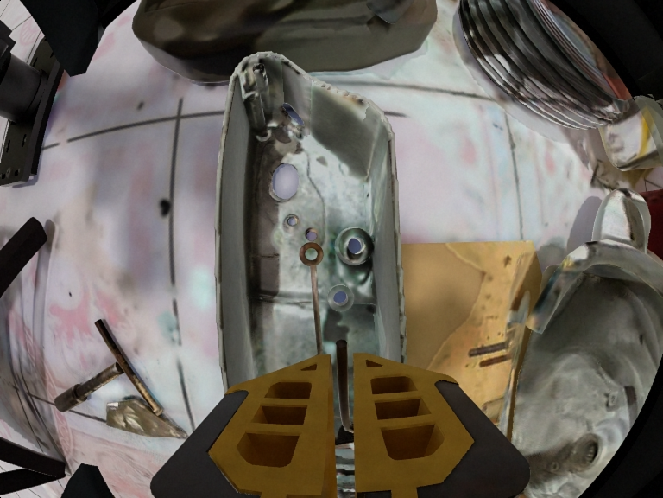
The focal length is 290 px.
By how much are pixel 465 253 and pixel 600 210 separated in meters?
0.153

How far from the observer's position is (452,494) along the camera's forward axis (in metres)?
0.026

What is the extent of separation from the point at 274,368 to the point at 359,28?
24.2 cm

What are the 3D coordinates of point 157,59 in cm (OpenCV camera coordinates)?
(-14.5, -15.8, 16.9)

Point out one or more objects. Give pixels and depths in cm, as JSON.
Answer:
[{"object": "rusty brown wrench", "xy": [314, 263], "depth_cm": 18.6}, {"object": "flat pointed shard", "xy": [123, 416], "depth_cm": 18.5}]

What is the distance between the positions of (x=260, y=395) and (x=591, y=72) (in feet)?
0.905

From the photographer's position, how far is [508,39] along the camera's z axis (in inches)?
5.85

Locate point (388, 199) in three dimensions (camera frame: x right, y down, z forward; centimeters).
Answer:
(2.9, -2.5, 14.1)

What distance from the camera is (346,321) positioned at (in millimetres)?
200

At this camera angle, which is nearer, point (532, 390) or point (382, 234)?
point (382, 234)

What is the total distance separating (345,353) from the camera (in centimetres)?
8.5

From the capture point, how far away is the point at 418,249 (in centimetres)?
20.3

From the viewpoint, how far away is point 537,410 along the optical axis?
18.0 cm

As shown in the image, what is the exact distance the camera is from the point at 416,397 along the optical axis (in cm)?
5.6

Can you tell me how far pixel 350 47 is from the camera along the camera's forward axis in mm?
164

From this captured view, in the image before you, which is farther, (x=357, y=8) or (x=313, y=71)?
(x=313, y=71)

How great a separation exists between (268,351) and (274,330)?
17mm
